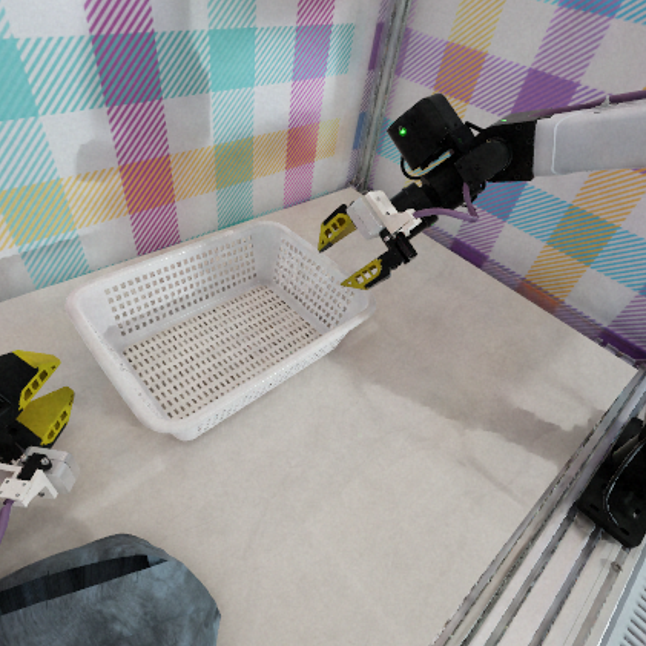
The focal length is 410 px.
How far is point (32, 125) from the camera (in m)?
0.55
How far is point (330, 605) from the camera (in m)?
0.41
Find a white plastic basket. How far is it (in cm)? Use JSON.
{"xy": [98, 329], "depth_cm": 55.8}
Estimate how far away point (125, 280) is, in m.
0.57
